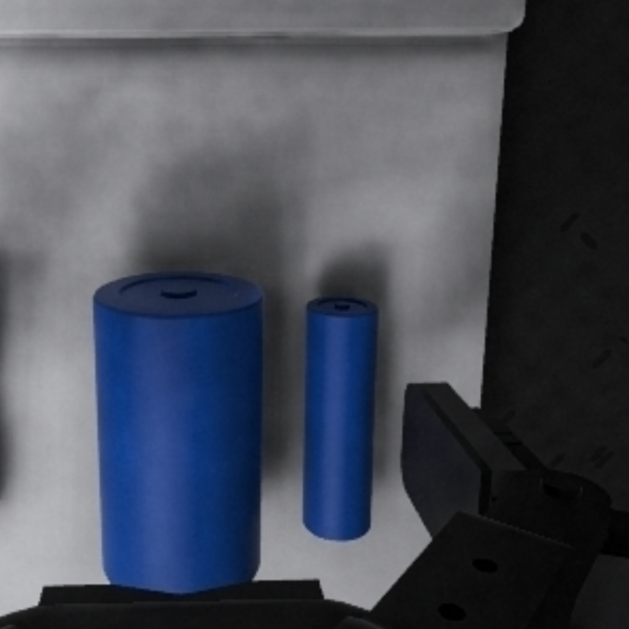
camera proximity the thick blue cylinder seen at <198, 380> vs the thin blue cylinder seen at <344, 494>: thick blue cylinder
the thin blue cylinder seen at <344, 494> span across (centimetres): 1.5
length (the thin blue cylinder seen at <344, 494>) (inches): 2.0
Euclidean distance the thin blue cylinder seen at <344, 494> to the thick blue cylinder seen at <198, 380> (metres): 0.048
